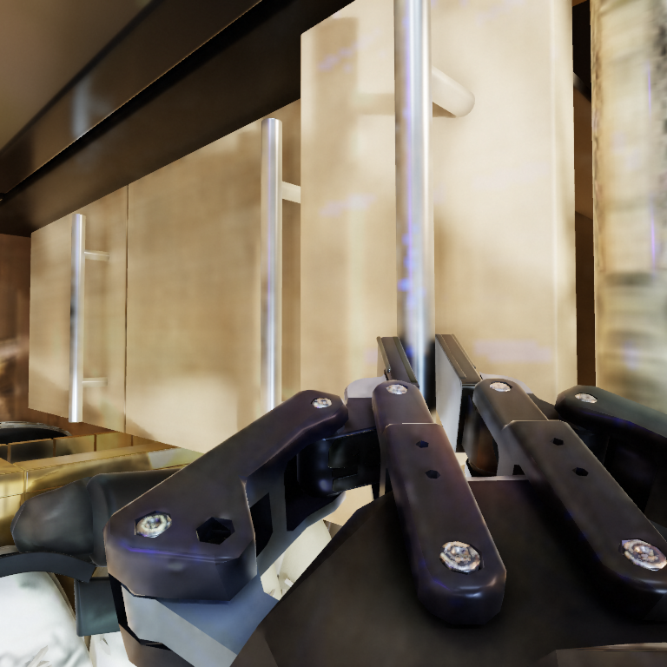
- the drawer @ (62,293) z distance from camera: 0.61 metres.
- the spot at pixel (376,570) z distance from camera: 0.08 metres.
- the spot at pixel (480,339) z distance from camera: 0.19 metres.
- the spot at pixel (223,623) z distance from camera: 0.07 metres.
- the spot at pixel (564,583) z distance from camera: 0.07 metres.
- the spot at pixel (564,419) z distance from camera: 0.12 metres.
